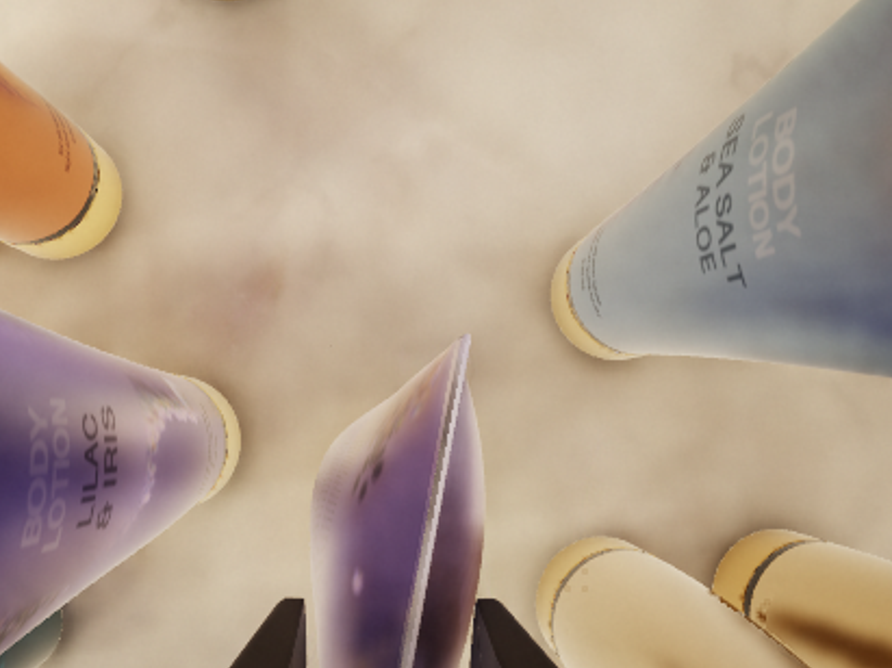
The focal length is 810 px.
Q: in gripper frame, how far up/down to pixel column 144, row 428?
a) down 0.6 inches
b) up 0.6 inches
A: a
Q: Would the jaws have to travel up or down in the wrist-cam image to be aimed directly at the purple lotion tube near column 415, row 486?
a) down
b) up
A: b
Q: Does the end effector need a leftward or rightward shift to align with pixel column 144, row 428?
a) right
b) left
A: b
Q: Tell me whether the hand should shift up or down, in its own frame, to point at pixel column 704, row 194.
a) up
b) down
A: a
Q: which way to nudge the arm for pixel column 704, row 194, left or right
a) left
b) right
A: b
